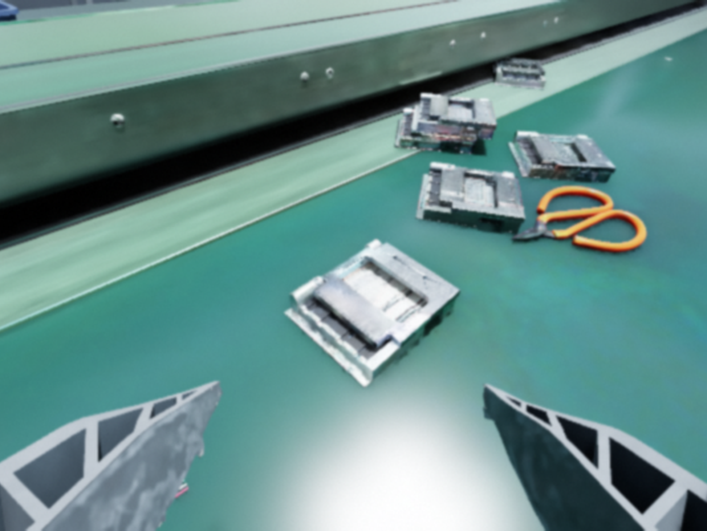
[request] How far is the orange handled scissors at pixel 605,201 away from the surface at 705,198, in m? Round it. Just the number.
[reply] 0.12
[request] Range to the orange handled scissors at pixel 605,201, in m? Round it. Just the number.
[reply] 0.35
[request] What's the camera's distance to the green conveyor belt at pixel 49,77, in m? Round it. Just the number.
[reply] 0.31
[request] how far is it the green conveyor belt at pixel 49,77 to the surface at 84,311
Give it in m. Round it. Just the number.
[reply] 0.20
